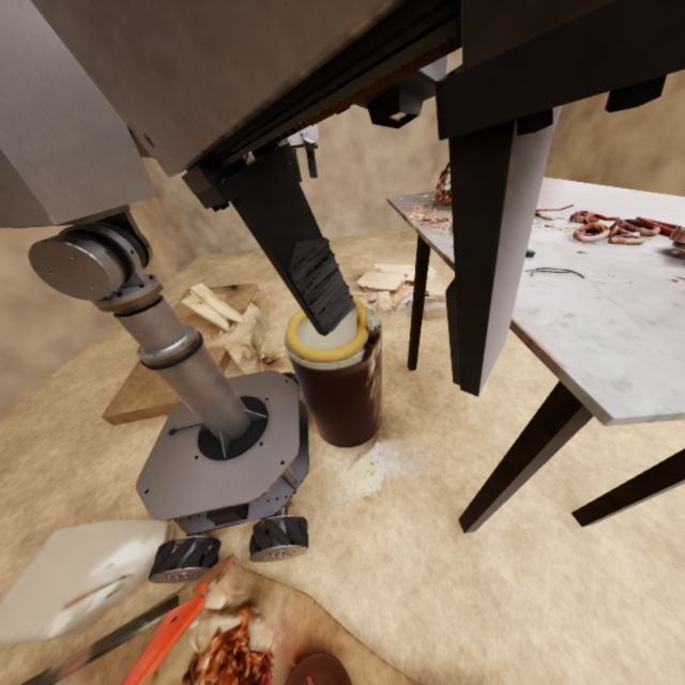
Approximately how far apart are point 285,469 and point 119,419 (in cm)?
122.2

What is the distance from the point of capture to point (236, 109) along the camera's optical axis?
0.05 metres

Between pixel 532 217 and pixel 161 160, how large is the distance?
0.12 metres

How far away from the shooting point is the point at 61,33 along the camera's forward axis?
6.7 cm

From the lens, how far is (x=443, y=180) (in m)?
0.68

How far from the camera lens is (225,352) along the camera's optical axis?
159.1cm

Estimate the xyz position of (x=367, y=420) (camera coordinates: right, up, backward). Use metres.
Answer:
(0.105, -0.325, -0.974)

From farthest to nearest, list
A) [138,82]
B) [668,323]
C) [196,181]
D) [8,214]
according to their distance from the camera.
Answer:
[8,214], [668,323], [196,181], [138,82]

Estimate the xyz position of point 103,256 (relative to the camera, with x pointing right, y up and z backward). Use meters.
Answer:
(-0.416, 0.150, -0.404)

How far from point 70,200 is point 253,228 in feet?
1.44

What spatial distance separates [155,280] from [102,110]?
28.3cm

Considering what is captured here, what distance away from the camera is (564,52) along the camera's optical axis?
2.3 cm

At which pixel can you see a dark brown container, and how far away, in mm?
(351, 400), 846 mm

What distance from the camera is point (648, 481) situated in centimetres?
56.8

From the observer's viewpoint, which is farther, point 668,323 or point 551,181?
point 551,181

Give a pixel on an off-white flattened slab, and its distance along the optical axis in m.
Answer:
[99, 568], 0.747 m

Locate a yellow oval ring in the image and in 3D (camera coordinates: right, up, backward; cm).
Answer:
(317, 353), at (-7.5, -3.4, -69.6)

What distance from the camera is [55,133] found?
314 mm

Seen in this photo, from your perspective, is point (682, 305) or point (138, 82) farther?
point (682, 305)

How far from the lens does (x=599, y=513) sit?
701 mm
